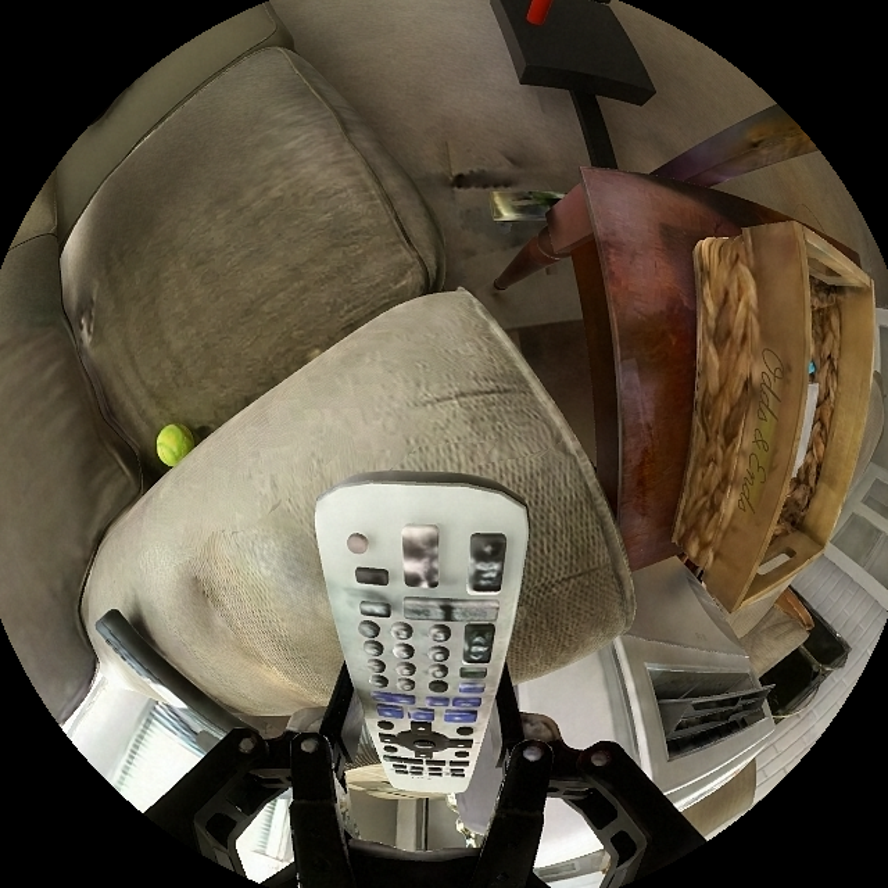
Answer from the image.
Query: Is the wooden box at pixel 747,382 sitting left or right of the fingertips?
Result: Pretty sure it's right.
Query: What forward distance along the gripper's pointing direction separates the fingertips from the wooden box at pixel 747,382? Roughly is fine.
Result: Close to 8 cm.
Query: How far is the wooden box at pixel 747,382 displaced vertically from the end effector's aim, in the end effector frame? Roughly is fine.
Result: Around 12 cm up, I think.
